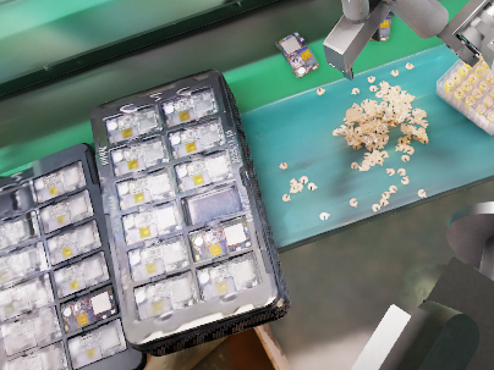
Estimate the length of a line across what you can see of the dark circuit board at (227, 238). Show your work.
Physical span ~ 13.0 cm
Edge pixels: (193, 250), (249, 231)
Apparent span = sqrt((249 - 193)**2 + (250 - 231)**2) = 59 px
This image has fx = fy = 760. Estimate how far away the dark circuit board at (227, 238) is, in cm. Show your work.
Distance = focal length * physical span / apparent span = 760 * 13.0 / 59 = 167.5 cm
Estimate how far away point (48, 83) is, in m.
2.113
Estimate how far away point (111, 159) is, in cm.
179.6
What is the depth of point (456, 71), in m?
1.829
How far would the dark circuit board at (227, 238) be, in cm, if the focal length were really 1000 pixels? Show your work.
Distance = focal length * physical span / apparent span = 1000 * 13.0 / 59 = 220.3 cm
